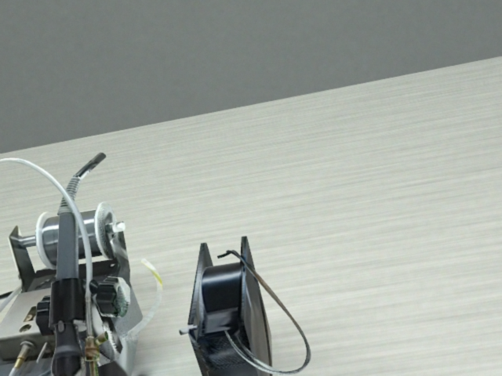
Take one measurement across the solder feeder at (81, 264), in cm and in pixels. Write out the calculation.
True size: about 11.1 cm
Endpoints: (15, 264), (129, 264)
Apparent size = 129 - 15 = 114 px
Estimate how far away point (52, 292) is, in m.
0.41
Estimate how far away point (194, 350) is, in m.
0.39
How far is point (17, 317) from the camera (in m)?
0.50
